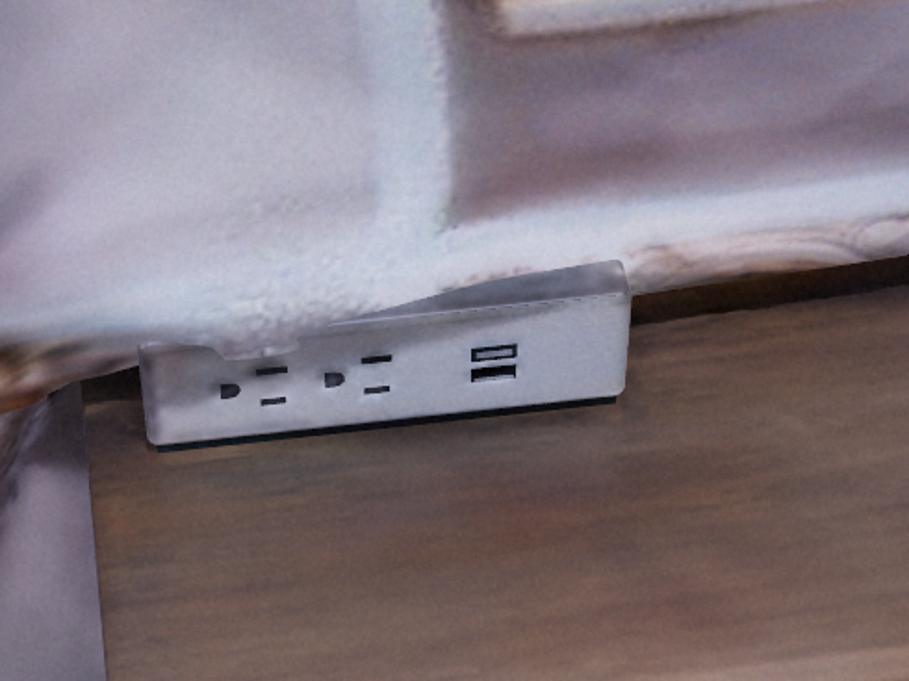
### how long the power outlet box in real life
0.138 meters

